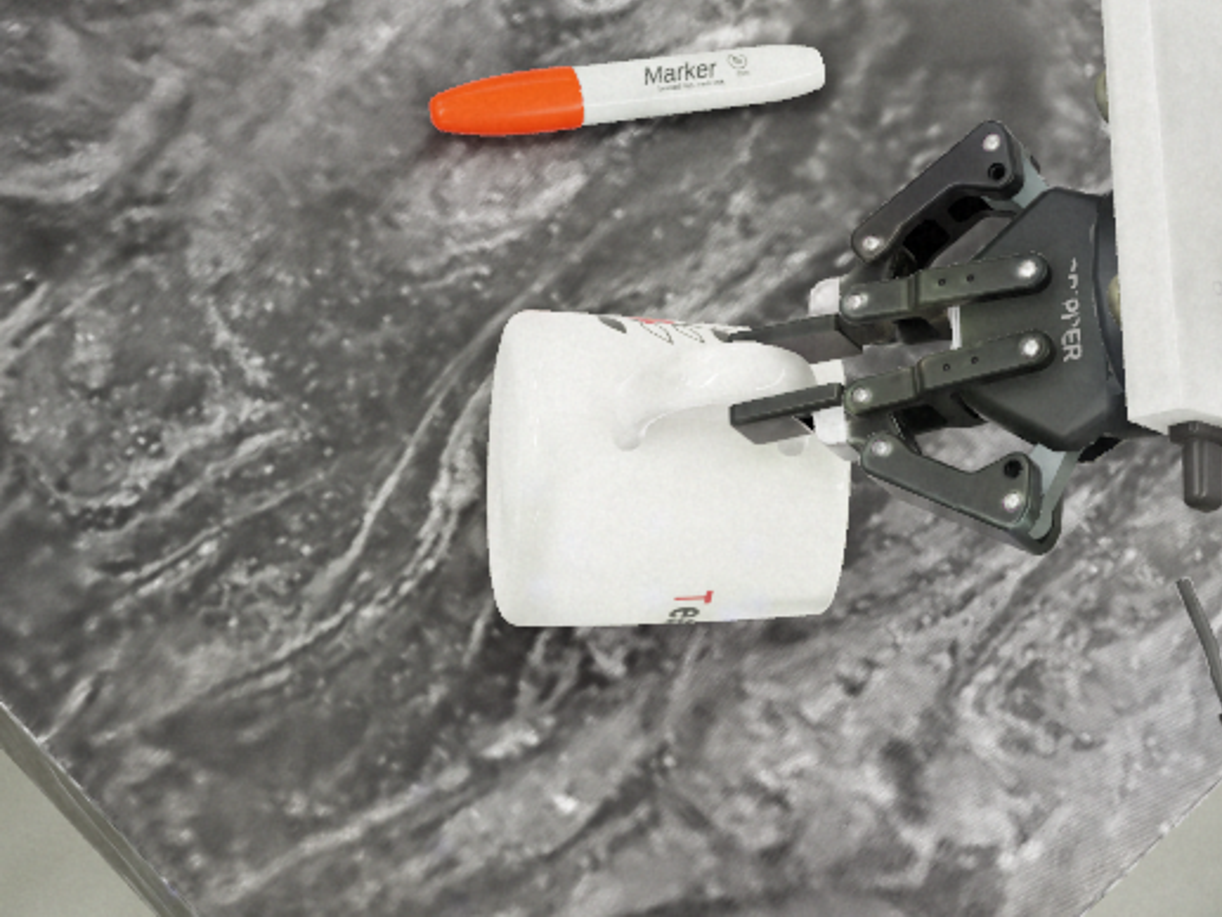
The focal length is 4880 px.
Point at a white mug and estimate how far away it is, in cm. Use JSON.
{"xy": [641, 417], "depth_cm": 148.8}
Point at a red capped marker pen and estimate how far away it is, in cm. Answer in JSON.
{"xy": [639, 76], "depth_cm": 165.0}
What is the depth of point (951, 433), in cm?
164.0
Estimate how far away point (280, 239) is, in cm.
162.0
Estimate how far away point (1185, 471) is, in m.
1.32
